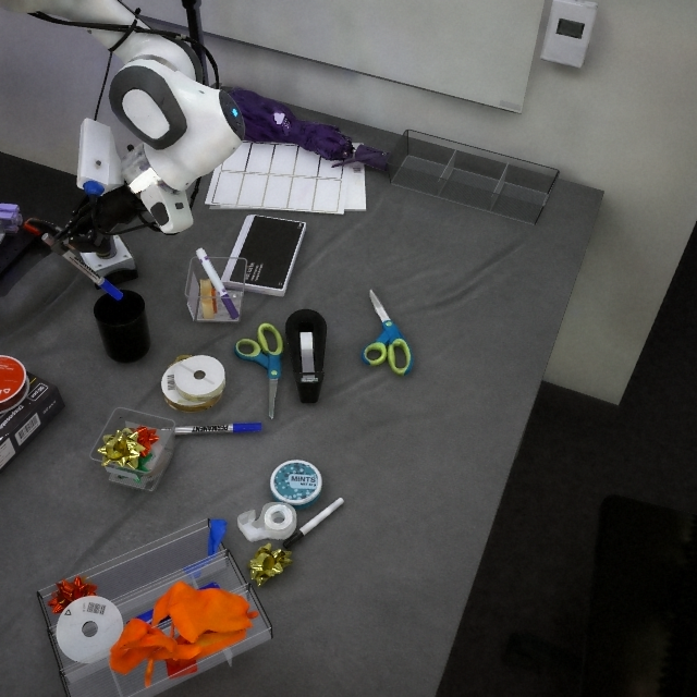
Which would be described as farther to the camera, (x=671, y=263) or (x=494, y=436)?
(x=671, y=263)

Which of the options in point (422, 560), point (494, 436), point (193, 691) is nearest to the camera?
point (193, 691)

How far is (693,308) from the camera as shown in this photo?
267.5cm

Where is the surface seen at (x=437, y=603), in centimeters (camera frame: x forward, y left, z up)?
(127.2, -12.5, -35.9)

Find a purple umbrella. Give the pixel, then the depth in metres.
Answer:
(253, 107), 1.909 metres

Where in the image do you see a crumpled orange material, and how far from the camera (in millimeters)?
[222,610], 1119 millimeters

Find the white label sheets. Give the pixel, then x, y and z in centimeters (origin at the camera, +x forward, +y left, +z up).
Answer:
(280,180), at (186.7, 14.1, 34.7)

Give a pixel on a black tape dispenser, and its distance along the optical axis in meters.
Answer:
[307, 362], 1.476 meters

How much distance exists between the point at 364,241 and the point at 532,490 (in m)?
0.85

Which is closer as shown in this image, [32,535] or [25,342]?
[32,535]

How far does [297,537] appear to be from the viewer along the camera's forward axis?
132.0 cm

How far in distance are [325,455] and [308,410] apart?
9.4cm

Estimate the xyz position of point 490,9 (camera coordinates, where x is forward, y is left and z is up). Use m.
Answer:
(1.704, -0.268, 0.639)

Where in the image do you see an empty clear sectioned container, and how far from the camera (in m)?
(530, 182), 1.867 m

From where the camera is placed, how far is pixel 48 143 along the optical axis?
97.65 inches

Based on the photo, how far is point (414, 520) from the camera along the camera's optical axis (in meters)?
1.36

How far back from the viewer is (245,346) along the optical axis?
61.95 inches

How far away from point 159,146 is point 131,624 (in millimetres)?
617

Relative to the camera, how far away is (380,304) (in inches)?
64.55

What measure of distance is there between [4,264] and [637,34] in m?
1.23

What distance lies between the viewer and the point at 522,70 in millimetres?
1765

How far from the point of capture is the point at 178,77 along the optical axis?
119.6cm
